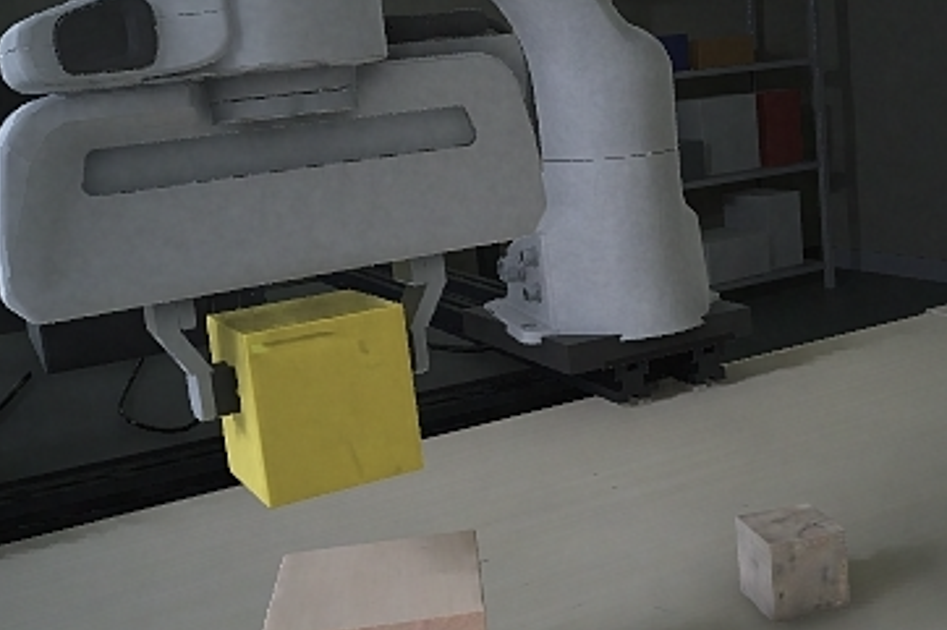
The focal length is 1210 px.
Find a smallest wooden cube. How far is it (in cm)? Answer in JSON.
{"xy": [804, 568], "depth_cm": 57.2}
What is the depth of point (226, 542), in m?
0.75
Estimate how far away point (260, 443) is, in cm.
42.3
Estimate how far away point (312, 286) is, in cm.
161.6
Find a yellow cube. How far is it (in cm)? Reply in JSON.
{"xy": [344, 393], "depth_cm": 43.6}
